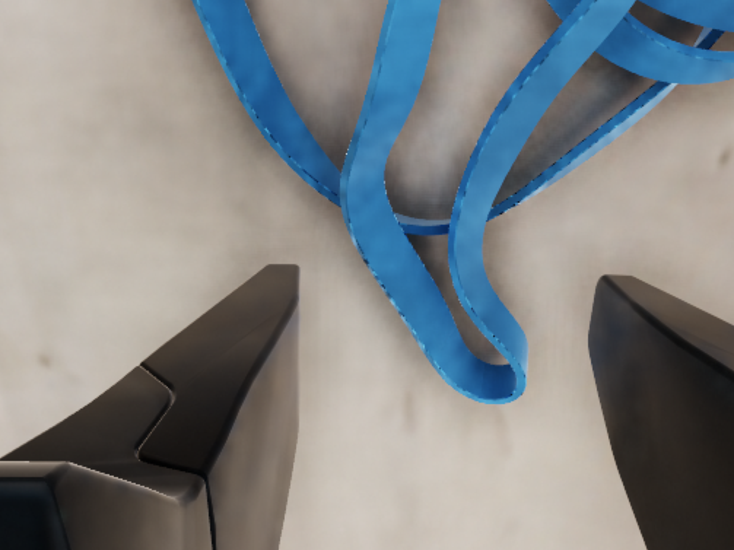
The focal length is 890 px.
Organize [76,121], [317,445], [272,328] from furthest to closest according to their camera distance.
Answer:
[317,445], [76,121], [272,328]

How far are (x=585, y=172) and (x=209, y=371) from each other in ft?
0.201

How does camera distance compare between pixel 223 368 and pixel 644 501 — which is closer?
pixel 223 368

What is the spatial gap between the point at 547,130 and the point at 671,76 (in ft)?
0.060

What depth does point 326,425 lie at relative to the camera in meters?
0.134

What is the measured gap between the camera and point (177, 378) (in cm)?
7.4

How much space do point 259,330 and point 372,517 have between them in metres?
0.068

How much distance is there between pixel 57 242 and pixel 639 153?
0.254 ft

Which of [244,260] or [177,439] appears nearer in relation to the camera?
[177,439]

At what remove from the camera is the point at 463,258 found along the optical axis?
10.9 centimetres

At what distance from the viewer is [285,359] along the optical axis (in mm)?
89

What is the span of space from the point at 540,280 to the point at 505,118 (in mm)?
38

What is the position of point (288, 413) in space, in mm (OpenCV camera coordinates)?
(-8, 15, 95)

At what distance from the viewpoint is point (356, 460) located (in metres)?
0.138

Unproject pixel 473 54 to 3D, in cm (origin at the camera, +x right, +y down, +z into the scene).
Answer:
(1.3, -2.7, 10.7)

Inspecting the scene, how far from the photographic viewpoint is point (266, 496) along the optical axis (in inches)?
3.35

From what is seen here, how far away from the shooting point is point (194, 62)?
0.351ft

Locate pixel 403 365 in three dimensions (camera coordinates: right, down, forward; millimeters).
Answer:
(5, 13, 129)

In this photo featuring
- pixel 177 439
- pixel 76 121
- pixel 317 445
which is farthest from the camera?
pixel 317 445

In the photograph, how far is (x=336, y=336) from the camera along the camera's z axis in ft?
0.416

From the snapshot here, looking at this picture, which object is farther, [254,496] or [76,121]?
[76,121]

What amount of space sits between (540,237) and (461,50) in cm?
2.8

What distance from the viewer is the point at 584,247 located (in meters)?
0.120
